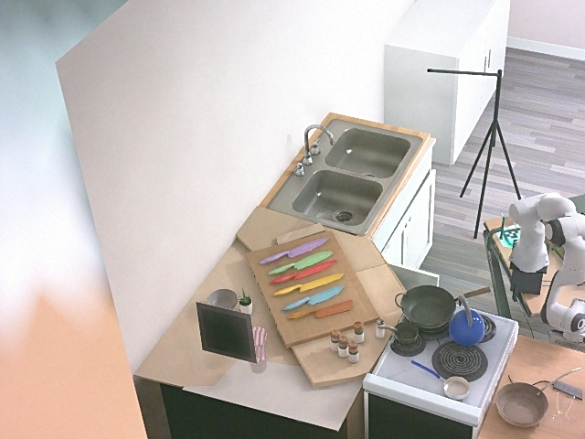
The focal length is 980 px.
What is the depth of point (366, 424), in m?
4.243
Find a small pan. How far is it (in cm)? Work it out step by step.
Location: (453, 385)
Edge pixels: (444, 388), (469, 388)
Span in pixels = 469 - 444 = 25 px
Real span: about 10.3 cm
Depth = focal length * real span / span in pixels = 980 * 10.3 / 25 = 403.8 cm
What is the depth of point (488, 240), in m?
4.963
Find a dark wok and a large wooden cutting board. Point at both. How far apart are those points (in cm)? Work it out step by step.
Dark wok: at (421, 308), depth: about 438.8 cm
Large wooden cutting board: at (309, 332), depth: about 434.0 cm
Offset in the image plane: about 51.3 cm
Depth offset = 438.8 - 434.0 = 4.8 cm
Total distance = sqrt(offset in the image plane^2 + depth offset^2) = sqrt(51.3^2 + 4.8^2) = 51.5 cm
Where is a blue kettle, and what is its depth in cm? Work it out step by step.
Location: (461, 337)
Edge pixels: (452, 316), (484, 326)
Span in pixels = sqrt((484 - 452)^2 + (326 - 316)^2) = 34 px
Real span: about 14.0 cm
Depth = focal length * real span / span in pixels = 980 * 14.0 / 34 = 403.5 cm
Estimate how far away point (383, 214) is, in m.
5.000
